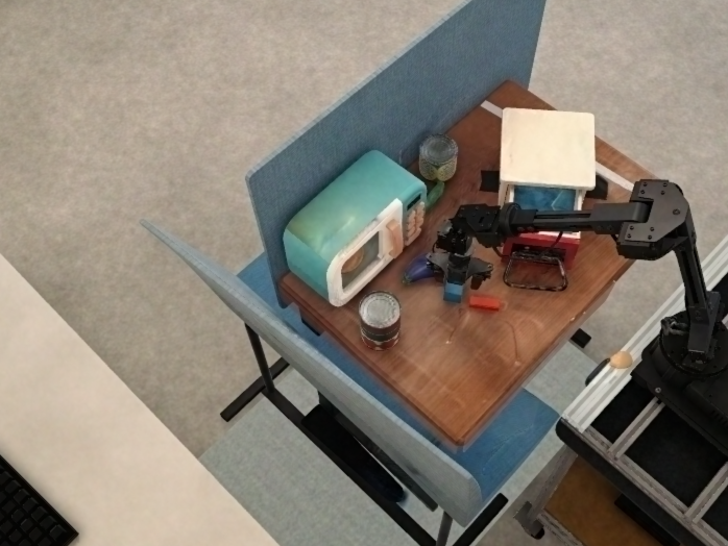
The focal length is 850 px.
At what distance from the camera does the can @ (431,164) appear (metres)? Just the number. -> 1.43
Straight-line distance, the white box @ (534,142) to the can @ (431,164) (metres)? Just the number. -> 0.18
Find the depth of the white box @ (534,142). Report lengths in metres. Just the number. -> 1.38
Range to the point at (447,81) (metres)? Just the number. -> 1.41
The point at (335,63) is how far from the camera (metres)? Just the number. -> 2.50
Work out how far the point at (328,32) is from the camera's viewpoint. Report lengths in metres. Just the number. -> 2.56
